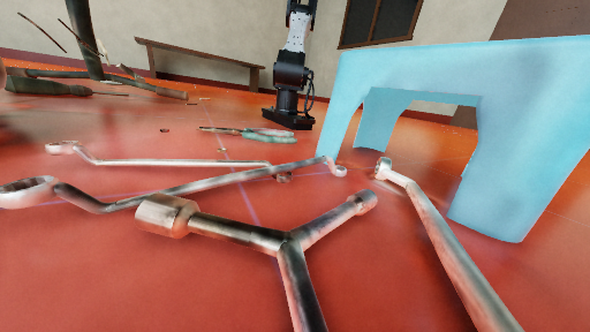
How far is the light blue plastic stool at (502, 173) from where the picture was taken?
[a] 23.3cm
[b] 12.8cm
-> [b]
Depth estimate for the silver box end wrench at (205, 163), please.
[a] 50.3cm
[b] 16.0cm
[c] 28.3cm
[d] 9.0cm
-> [b]
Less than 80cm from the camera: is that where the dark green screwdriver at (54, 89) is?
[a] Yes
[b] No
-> [a]
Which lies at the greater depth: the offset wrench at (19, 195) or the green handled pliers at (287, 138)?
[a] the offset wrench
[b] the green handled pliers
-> [b]
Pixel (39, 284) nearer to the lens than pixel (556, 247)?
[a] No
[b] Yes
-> [b]
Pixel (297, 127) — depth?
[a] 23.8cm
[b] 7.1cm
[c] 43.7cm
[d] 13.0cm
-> [c]
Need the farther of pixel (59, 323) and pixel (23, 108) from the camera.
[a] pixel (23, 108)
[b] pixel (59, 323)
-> [a]
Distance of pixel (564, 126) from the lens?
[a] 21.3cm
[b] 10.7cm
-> [b]
